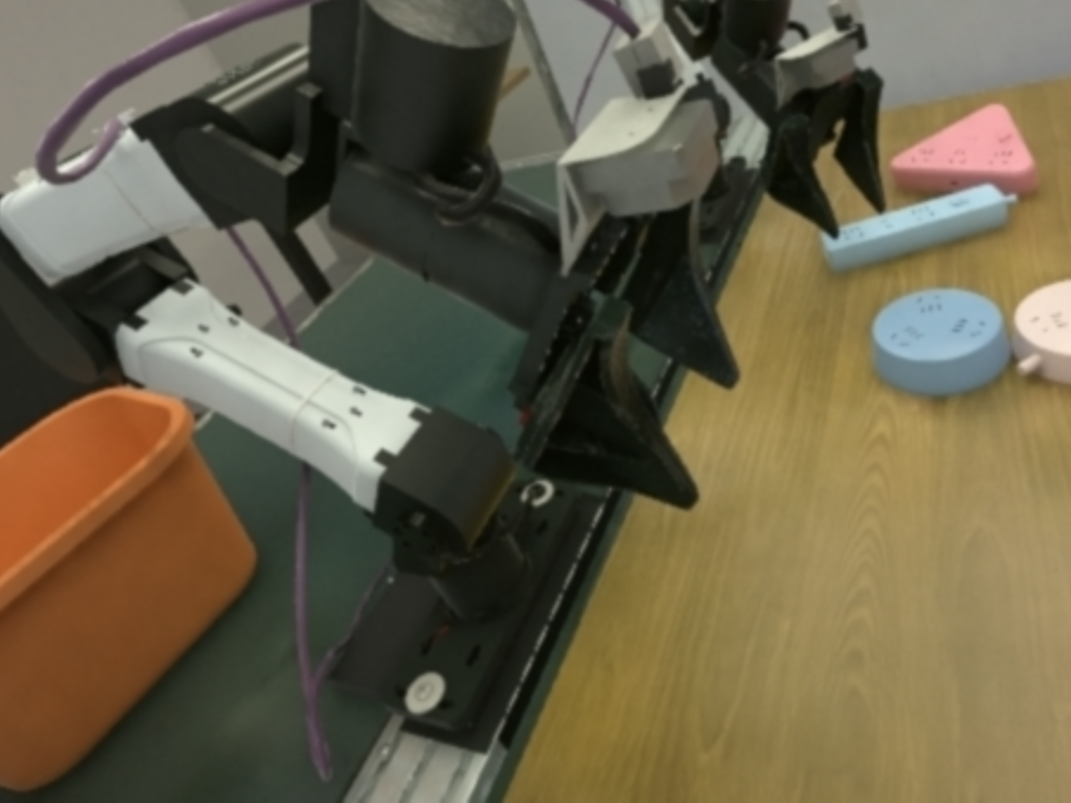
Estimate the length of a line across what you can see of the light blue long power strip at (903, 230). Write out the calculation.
Actual size ≈ 19.2 cm
Opposite edges: (824, 253), (1016, 198)
Apparent size = √((1016 − 824)² + (253 − 198)²) = 200 px
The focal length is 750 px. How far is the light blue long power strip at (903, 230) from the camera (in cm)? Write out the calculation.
Distance = focal length × actual size ÷ apparent size = 750 × 19.2 ÷ 200 = 72.0 cm
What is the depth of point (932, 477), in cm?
53.1
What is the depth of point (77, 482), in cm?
73.1
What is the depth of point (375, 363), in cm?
95.8
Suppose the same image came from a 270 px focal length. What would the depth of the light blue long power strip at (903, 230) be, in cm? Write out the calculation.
Distance = focal length × actual size ÷ apparent size = 270 × 19.2 ÷ 200 = 25.9 cm
